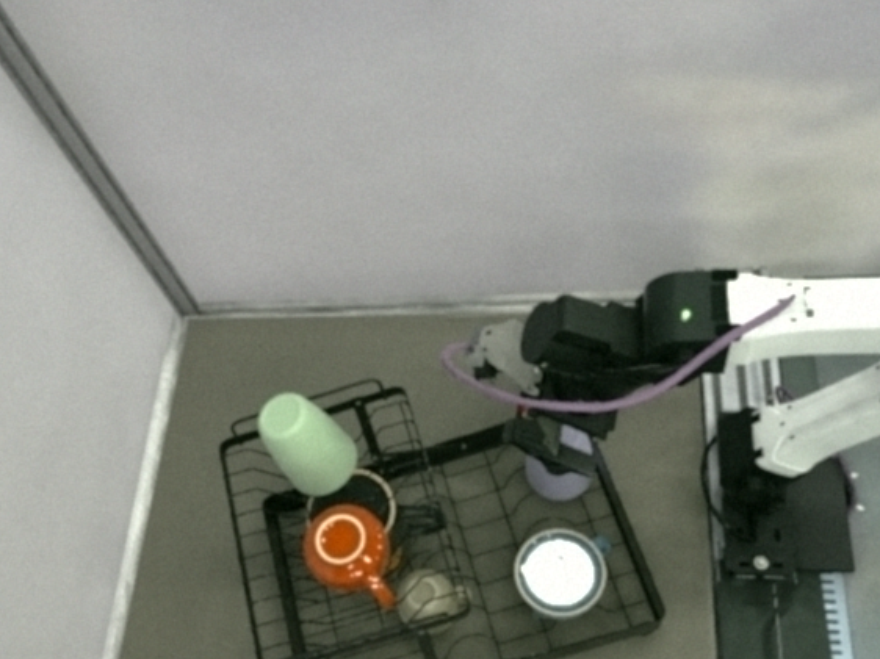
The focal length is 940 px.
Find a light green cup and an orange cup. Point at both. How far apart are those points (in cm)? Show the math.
Light green cup: at (334, 459), depth: about 96.5 cm
Orange cup: at (342, 543), depth: about 90.7 cm
Offset in the image plane: about 7.9 cm
Depth offset = 96.5 - 90.7 = 5.8 cm
Distance = sqrt(offset in the image plane^2 + depth offset^2) = sqrt(7.9^2 + 5.8^2) = 9.8 cm
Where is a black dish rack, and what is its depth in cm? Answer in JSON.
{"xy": [387, 465], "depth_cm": 114.6}
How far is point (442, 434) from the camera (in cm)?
121.6
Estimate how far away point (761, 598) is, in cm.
104.4
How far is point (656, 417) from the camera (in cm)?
116.7
